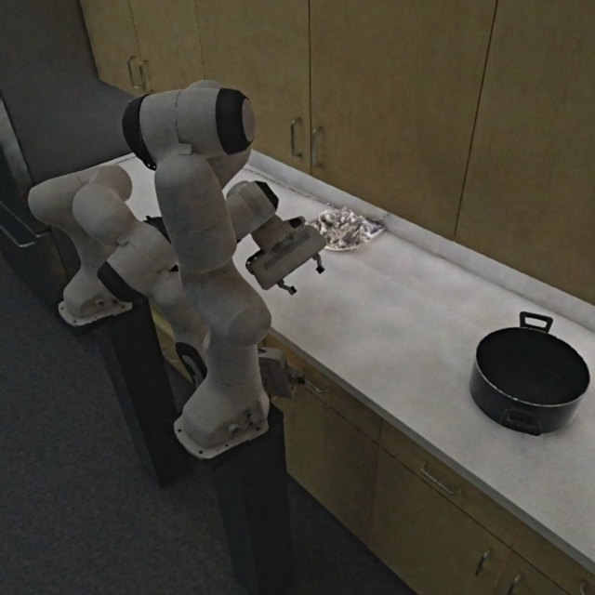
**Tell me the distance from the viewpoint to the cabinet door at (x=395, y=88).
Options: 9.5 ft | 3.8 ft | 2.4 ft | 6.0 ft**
3.8 ft

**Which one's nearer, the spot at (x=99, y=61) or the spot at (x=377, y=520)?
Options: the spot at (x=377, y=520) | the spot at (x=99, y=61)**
the spot at (x=377, y=520)

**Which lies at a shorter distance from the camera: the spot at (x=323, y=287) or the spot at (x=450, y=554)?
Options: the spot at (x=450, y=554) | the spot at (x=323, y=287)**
the spot at (x=450, y=554)

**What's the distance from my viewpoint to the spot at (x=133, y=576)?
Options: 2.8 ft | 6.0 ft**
6.0 ft

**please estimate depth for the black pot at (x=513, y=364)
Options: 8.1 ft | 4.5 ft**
4.5 ft

